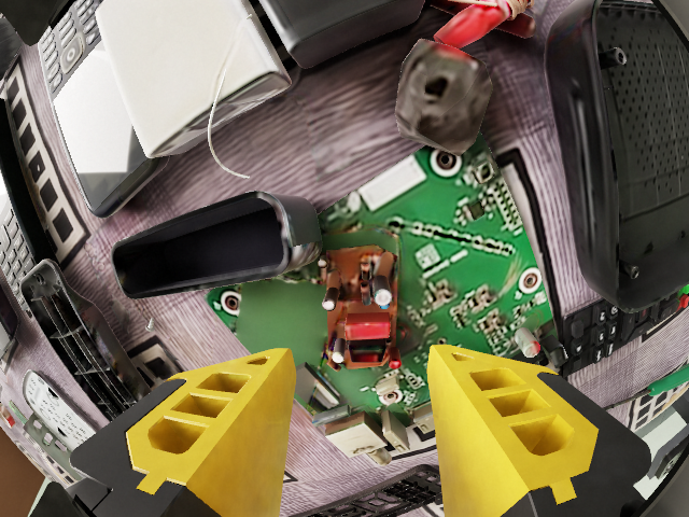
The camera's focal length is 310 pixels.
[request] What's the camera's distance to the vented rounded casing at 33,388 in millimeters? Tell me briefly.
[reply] The vented rounded casing at 33,388 appears at a camera distance of 168 millimeters.
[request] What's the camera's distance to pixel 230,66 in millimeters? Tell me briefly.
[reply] Pixel 230,66 appears at a camera distance of 68 millimeters.
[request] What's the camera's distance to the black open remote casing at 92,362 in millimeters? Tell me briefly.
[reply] The black open remote casing at 92,362 appears at a camera distance of 122 millimeters.
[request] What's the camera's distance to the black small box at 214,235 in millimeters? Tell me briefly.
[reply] The black small box at 214,235 appears at a camera distance of 111 millimeters.
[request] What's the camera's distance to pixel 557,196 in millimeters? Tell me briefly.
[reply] Pixel 557,196 appears at a camera distance of 101 millimeters.
